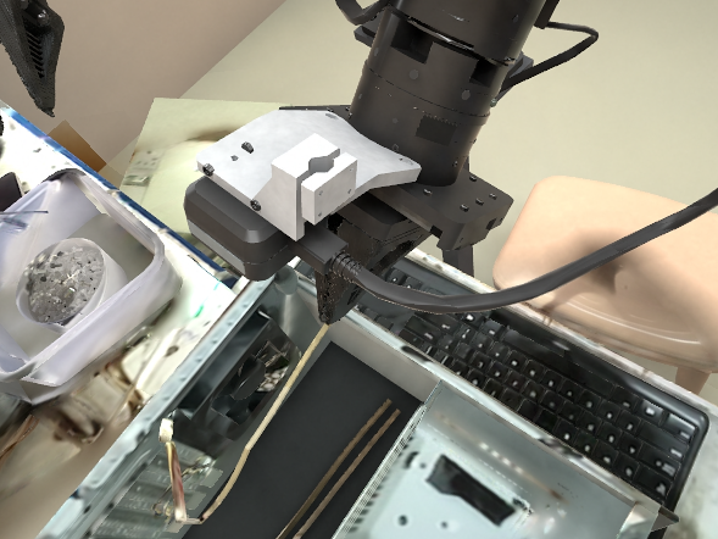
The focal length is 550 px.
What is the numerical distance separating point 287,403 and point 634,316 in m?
0.747

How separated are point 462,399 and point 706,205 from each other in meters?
0.196

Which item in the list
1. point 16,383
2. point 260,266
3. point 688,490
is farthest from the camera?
point 16,383

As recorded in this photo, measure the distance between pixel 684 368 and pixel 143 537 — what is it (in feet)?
3.078

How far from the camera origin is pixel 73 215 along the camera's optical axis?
63.0cm

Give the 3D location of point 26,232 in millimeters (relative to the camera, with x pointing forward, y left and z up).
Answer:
(607, 359, 40)

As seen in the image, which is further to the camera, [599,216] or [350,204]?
[599,216]

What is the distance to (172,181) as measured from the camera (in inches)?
54.98

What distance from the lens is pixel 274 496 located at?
45.8 cm

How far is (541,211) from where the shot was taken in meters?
1.122

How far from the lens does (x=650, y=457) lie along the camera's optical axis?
492 mm

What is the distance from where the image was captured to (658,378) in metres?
0.526

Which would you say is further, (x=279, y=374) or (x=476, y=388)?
(x=279, y=374)

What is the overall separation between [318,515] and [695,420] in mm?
351

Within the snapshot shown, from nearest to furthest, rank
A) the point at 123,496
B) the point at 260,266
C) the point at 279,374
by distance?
the point at 260,266
the point at 123,496
the point at 279,374

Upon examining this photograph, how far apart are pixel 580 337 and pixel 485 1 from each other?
438mm

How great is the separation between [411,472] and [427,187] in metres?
0.192

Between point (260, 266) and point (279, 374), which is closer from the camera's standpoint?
point (260, 266)

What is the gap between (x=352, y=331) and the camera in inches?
15.91

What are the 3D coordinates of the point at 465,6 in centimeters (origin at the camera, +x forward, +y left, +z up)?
(19.6, -3.8, 9.4)

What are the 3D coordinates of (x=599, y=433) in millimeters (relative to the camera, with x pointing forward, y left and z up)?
(511, -223, -152)

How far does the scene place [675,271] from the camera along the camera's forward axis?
39.75 inches

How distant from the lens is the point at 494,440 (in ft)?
1.115
